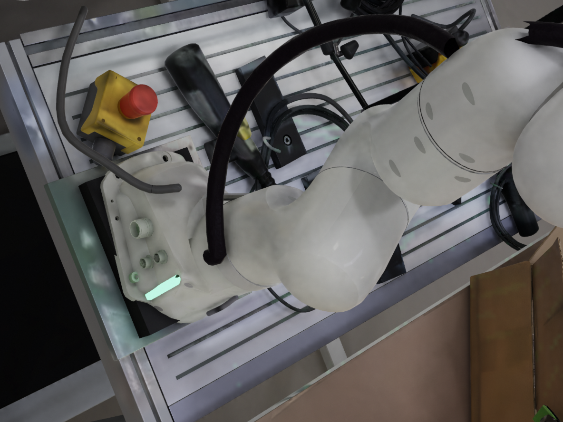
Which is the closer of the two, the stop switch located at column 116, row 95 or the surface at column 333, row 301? The surface at column 333, row 301.
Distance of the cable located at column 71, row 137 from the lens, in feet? Roughly 4.2 feet.
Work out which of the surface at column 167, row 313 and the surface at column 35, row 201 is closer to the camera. The surface at column 167, row 313.
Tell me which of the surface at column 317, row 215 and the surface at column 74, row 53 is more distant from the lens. The surface at column 74, row 53.
